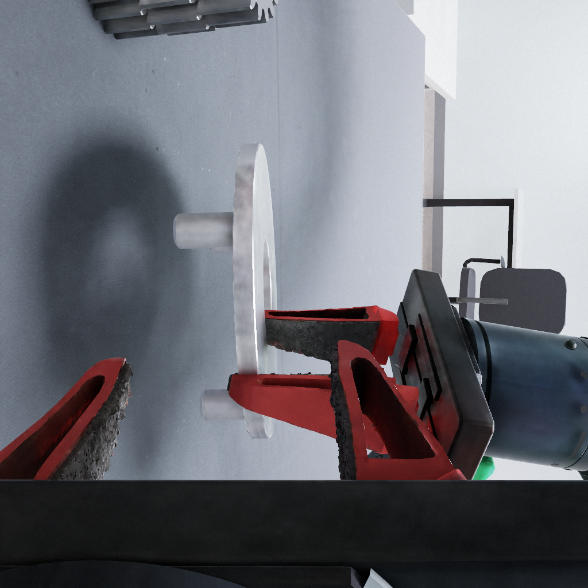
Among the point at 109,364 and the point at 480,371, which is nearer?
the point at 109,364

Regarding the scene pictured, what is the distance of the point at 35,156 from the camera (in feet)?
0.941

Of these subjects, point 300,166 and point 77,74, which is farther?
point 300,166

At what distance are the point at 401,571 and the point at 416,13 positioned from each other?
169.4 centimetres

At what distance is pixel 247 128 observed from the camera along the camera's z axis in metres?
0.473

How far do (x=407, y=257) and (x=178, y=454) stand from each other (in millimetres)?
621

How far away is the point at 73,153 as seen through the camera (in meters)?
0.309

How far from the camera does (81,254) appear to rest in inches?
12.44

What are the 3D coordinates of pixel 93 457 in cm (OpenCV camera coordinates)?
(-3.6, 2.9, 12.5)

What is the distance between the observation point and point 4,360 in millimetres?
275

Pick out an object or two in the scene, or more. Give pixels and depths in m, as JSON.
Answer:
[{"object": "silver carrier plate", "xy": [254, 192], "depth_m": 0.276}]

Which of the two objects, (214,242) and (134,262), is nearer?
(214,242)

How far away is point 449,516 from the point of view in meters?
0.067

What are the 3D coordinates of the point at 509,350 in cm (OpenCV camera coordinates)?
(8.6, 2.3, 28.1)

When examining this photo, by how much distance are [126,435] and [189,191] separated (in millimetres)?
142

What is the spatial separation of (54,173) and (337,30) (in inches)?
16.57

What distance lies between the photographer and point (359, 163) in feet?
2.390

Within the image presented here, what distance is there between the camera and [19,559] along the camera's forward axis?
0.203 ft
